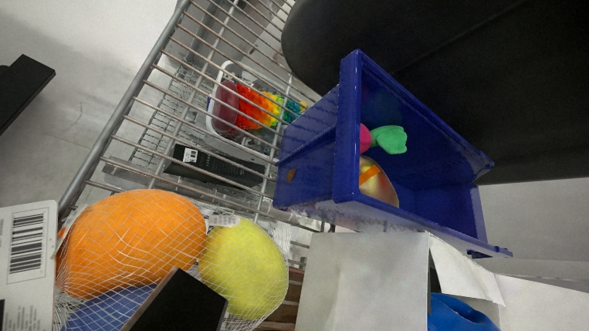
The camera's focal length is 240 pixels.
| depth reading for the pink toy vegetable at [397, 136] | 25 cm |
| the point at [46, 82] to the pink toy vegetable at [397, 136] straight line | 94 cm |
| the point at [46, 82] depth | 69 cm |
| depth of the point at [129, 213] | 15 cm |
